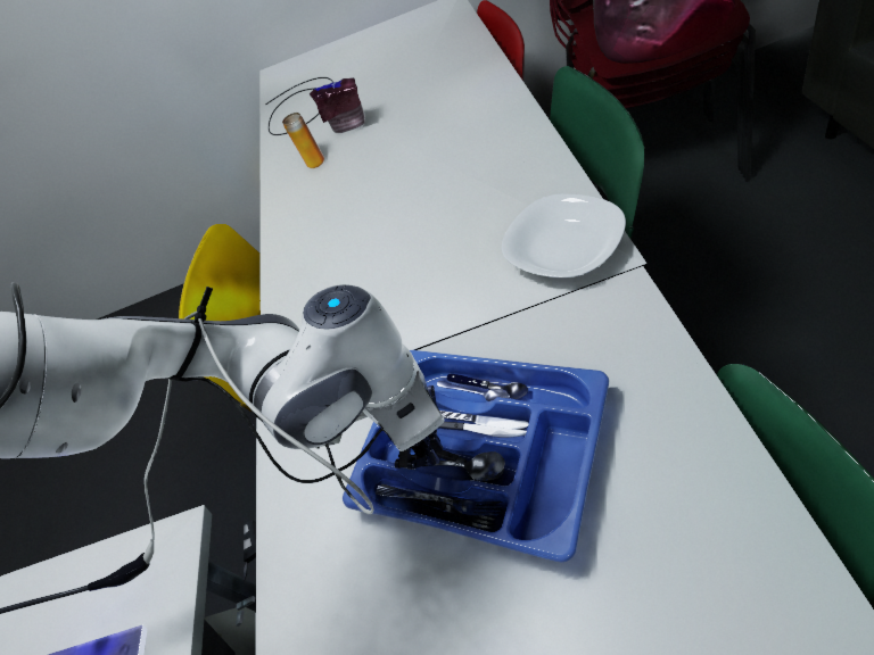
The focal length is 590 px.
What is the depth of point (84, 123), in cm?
210.8
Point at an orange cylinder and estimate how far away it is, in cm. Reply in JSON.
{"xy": [310, 158], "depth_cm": 153.1}
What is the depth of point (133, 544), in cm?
96.7
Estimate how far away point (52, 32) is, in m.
1.886
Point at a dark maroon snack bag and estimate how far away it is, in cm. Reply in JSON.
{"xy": [343, 109], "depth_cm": 153.5}
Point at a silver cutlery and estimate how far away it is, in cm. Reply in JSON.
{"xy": [491, 459], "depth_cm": 86.3}
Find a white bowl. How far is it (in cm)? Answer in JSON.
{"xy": [588, 221], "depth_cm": 111.4}
